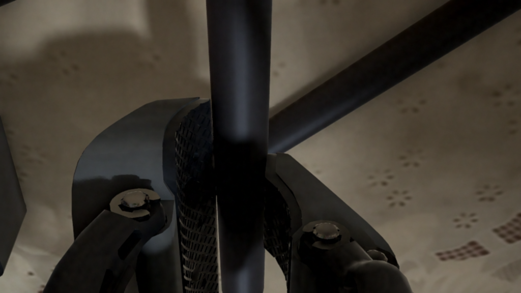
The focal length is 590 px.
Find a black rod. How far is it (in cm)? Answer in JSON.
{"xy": [436, 26], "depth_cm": 17.9}
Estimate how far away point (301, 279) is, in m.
0.11
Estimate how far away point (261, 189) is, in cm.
15.4
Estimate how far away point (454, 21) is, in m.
0.18
